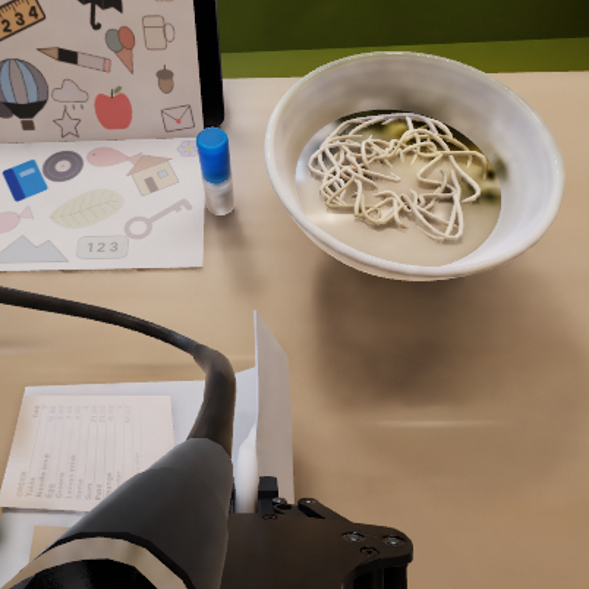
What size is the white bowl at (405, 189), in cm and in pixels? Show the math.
Real span ≈ 20.4 cm
Edges: (265, 166), (563, 166)
Span in pixels = 563 - 265 = 298 px
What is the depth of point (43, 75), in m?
0.40
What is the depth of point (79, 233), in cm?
38.2
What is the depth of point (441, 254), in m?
0.30
